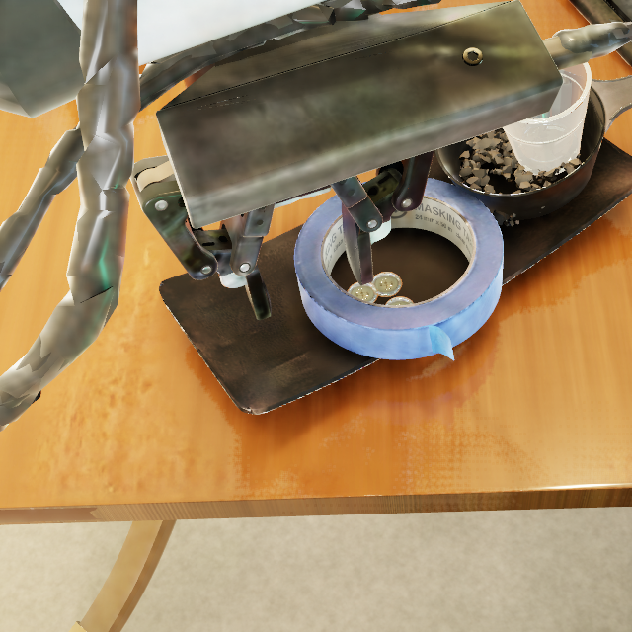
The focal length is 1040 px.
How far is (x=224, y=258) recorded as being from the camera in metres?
0.483

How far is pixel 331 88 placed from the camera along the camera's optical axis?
341 millimetres

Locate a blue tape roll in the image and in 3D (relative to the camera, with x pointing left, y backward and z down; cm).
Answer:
[452,309], at (-6.7, -50.5, -0.3)

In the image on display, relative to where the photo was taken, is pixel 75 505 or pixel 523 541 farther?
pixel 523 541

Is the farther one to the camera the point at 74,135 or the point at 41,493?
the point at 41,493

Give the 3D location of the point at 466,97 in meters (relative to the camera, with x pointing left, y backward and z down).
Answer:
(-0.050, -0.342, -0.072)

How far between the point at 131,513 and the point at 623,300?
11.06 inches

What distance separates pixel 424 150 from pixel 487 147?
0.232 meters

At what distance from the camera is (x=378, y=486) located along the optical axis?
1.662 ft

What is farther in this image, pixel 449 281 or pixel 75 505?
pixel 449 281

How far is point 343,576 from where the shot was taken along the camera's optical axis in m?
1.282

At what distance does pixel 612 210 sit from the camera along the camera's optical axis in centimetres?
58.9

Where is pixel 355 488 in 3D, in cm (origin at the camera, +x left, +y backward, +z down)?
(-2.0, -50.7, 8.4)

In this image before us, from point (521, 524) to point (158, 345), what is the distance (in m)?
0.838

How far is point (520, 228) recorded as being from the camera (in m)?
0.571

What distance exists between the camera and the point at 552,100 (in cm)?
35.6

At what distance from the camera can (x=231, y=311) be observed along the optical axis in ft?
1.804

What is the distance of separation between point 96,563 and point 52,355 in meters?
1.161
